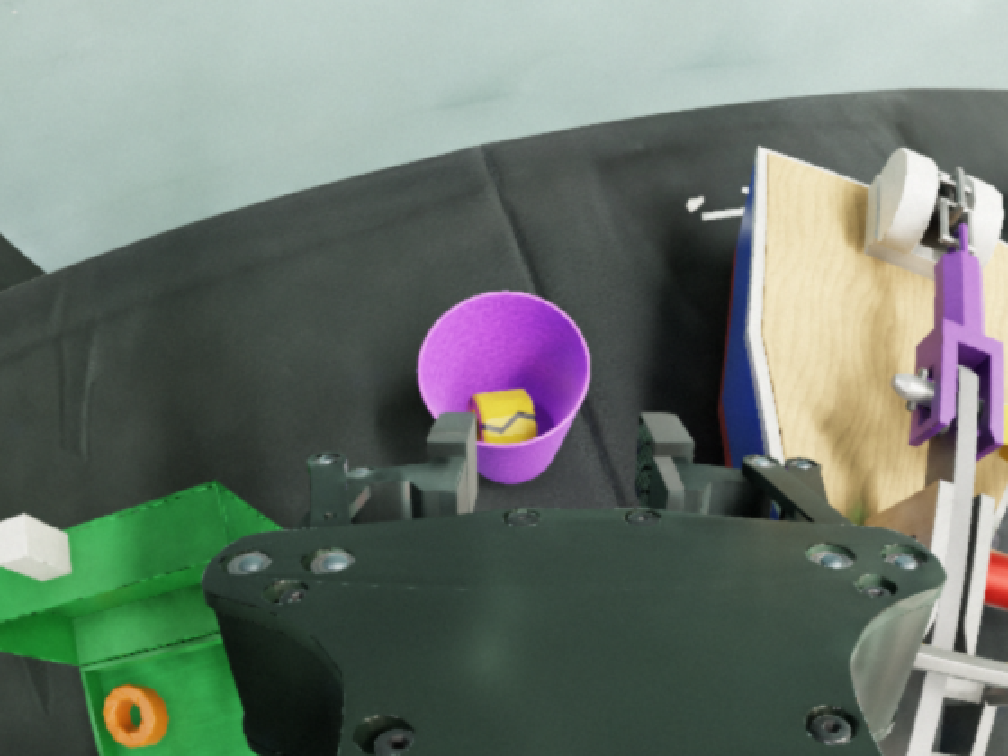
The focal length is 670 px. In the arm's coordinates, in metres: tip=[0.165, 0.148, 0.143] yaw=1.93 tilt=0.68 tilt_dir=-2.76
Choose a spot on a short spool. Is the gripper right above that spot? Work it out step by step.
Short spool: at (159, 724)
Spot straight below the gripper: (544, 567)
Gap right in the picture: about -0.176 m
Gap up in the picture: about -0.087 m
Picture right, in the arm's axes = (cos(yaw), sin(yaw)) = (cos(1.93), sin(1.93)) = (-0.352, 0.936)
Picture up, in the arm's axes = (-sin(yaw), cos(yaw)) = (-0.936, -0.352)
Move = gap right * picture right + gap up * picture up = -0.176 * (-0.352, 0.936) + (-0.087) * (-0.936, -0.352) = (0.143, -0.134) m
New position = tip + move = (0.165, 0.148) + (0.143, -0.134) = (0.308, 0.014) m
Distance to move = sqrt(0.143^2 + (-0.134)^2) = 0.196 m
Lined up (within 0.02 m)? 0.196 >= 0.02, so no
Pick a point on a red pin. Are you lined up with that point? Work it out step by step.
Red pin: at (1005, 571)
Spot straight below the gripper: (544, 567)
Gap right in the picture: about 0.136 m
Gap up in the picture: about -0.030 m
Picture right, in the arm's axes = (cos(yaw), sin(yaw)) = (cos(1.93), sin(1.93)) = (-0.352, 0.936)
Picture up, in the arm's axes = (-sin(yaw), cos(yaw)) = (-0.936, -0.352)
Move = gap right * picture right + gap up * picture up = 0.136 * (-0.352, 0.936) + (-0.030) * (-0.936, -0.352) = (-0.020, 0.138) m
New position = tip + move = (0.165, 0.148) + (-0.020, 0.138) = (0.145, 0.286) m
Distance to move = sqrt((-0.020)^2 + 0.138^2) = 0.139 m
Lined up (within 0.02 m)? 0.139 >= 0.02, so no
